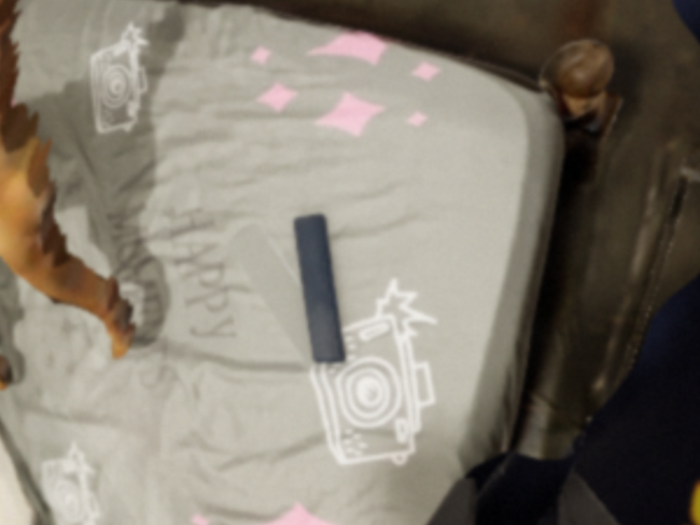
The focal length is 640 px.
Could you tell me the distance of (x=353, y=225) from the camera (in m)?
0.71

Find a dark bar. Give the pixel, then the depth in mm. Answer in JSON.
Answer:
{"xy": [311, 257], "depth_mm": 711}

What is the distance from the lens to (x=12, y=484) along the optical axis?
783mm

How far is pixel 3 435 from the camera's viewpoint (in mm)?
842

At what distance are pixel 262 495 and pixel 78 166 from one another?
0.50 metres

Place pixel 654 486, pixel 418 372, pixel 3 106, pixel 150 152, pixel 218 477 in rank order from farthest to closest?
pixel 150 152
pixel 218 477
pixel 418 372
pixel 3 106
pixel 654 486

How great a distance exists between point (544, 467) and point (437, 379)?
0.60 meters

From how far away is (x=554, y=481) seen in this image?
9.4 centimetres

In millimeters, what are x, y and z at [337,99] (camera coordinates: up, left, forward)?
(186, 18, 725)

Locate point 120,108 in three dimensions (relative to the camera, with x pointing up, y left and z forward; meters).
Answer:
(0.201, 0.313, 0.813)

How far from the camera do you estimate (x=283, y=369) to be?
72.2cm

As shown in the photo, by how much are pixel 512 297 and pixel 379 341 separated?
152 millimetres

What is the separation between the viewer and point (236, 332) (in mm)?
740

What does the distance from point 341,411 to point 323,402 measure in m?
0.02

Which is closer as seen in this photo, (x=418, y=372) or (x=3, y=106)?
(x=3, y=106)

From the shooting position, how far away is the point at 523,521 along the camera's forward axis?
3.66 inches

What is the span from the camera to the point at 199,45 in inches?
30.65

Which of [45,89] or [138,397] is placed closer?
[138,397]
